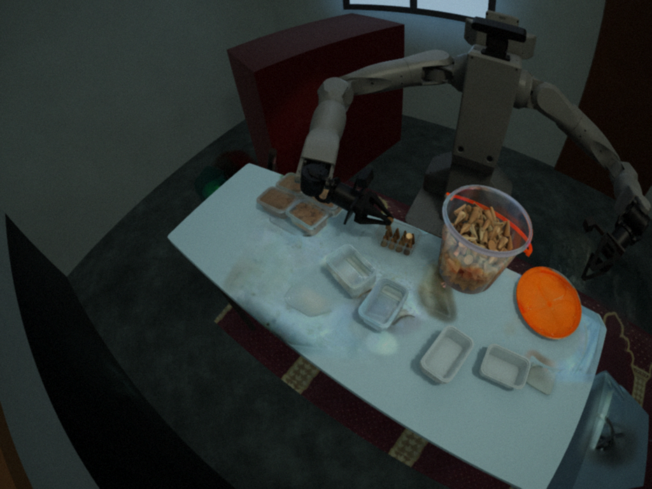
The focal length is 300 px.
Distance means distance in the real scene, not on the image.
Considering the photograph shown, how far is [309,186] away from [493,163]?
2.459ft

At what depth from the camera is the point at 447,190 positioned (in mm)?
1286

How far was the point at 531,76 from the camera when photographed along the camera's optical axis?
0.770 metres

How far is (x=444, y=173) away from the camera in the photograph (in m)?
1.437

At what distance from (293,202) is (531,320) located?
2.331 feet

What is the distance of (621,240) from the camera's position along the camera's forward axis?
0.471 meters

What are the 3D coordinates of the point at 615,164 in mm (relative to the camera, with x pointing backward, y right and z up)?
(-708, 1057, 292)

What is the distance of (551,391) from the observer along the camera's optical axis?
0.476 meters

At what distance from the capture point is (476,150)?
1001 millimetres

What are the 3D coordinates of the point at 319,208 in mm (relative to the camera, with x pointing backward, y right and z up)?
(-830, -17, 100)

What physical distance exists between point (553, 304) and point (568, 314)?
52 millimetres

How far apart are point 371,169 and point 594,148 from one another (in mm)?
886

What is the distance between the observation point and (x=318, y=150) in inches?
29.41

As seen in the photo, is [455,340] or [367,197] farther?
[367,197]

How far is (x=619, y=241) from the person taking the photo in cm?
47.3

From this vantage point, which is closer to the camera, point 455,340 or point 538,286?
point 455,340

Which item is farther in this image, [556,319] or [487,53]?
[487,53]

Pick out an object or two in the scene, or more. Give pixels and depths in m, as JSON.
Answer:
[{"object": "clear bucket", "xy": [471, 271], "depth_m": 0.587}, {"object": "filled container", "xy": [273, 199], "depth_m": 0.878}, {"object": "plastic container", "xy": [513, 365], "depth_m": 0.539}, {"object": "flat pale square", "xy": [546, 377], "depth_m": 0.499}, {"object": "orange bucket lid", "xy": [542, 287], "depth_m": 0.632}]
